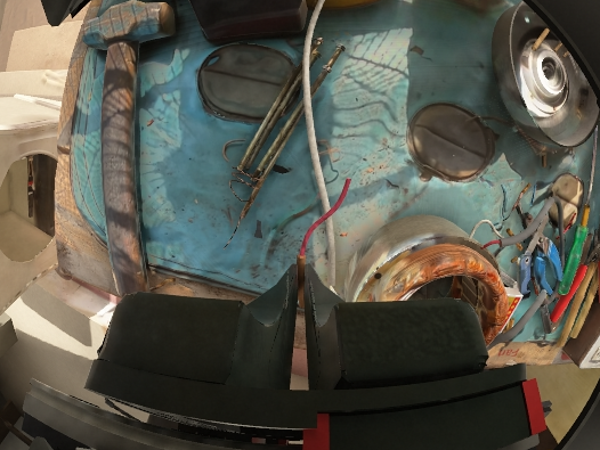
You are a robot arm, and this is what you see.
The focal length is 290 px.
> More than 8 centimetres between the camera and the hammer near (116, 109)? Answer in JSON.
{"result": true}
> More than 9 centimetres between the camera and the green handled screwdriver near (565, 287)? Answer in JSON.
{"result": true}
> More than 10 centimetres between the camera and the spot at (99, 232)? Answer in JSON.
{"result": true}
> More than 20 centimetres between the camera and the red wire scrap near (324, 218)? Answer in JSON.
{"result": false}
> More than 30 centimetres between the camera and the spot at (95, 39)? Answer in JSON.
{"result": false}
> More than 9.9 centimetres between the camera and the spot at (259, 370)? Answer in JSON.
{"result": false}
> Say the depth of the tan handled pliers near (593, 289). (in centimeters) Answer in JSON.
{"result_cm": 23}
